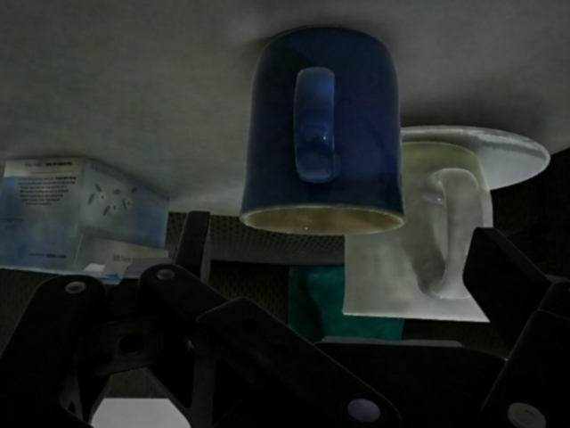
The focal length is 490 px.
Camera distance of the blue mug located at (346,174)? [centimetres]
about 15.9 centimetres

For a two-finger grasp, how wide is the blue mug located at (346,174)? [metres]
about 0.055 metres

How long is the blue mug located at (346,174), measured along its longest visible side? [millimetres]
about 86 millimetres

